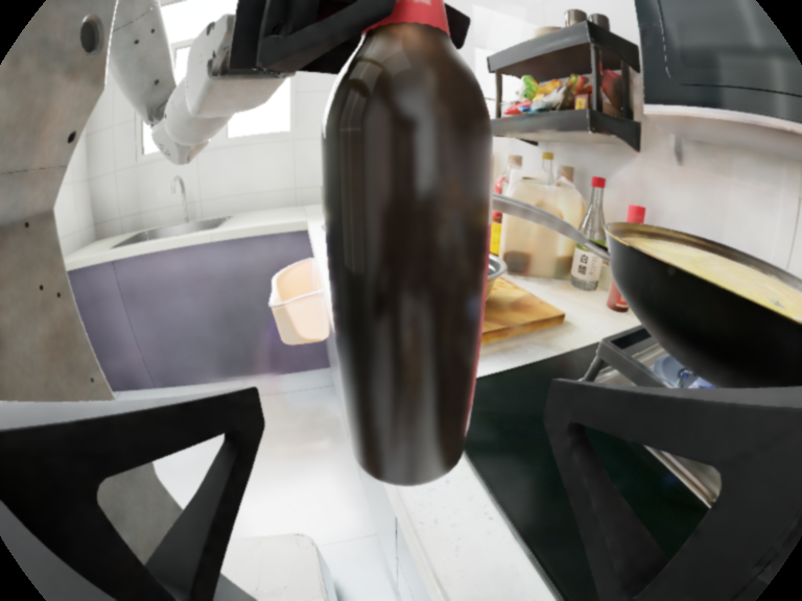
Input: What left-right shift would put the TCP in line with the burner pan support at pixel x=621, y=362? (Unit: cm) Just the number. Positive means left.
Output: -20.8
Input: What distance is the dark soy sauce bottle at pixel x=433, y=135 from the robot's fingertips? (Unit: cm) Just the number.
Output: 7.8
Input: Please state the horizontal and vertical adjustment that aligns the gripper's axis with the spot at x=380, y=39. (Unit: cm) Just the number. Use signs: + is left and up.
Output: 0.7, 11.3
Input: Report the distance the burner pan support at pixel x=621, y=362 lies ahead of the fingertips along the gripper's heading. (Unit: cm) Just the number.
Output: 15.3
Input: Would the hand remain short of the spot at x=69, y=380 following a 9 centimeters forward move along its axis? Yes or no?
Output: No.
Input: Along the gripper frame's vertical axis, how far is the spot at x=69, y=380 from where the gripper points? (Unit: cm) Just the number. Positive means up.
Output: -4.0
Input: In the approach direction, what's the distance between the fingertips and the spot at x=366, y=118? (Unit: cm) Just the number.
Output: 1.5
Input: how much do we translate the arm in the plane perpendicular to the gripper's axis to target the spot at x=366, y=118
(Unit: cm) Just the number. Positive means left and up.
Output: 1.0, 8.1
